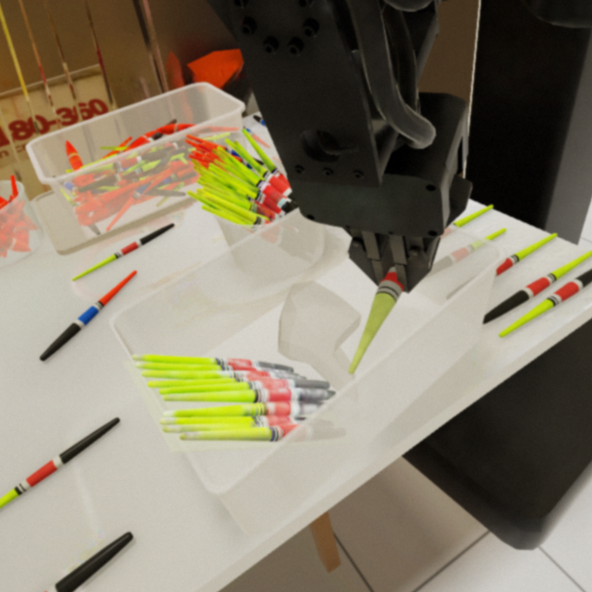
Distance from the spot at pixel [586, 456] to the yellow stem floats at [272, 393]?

Best guess: 0.719 m.

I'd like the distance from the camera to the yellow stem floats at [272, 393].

Estimated at 0.270 m.

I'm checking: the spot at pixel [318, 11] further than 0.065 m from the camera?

Yes

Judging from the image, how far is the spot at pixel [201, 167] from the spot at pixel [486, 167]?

Just about 0.520 m.

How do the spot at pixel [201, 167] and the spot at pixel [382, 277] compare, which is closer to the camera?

The spot at pixel [382, 277] is nearer.

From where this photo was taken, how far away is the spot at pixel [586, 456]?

Estimated at 0.761 m.

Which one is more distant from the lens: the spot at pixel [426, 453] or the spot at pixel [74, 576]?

The spot at pixel [426, 453], it's more distant.

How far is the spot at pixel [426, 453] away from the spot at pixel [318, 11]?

0.818 m

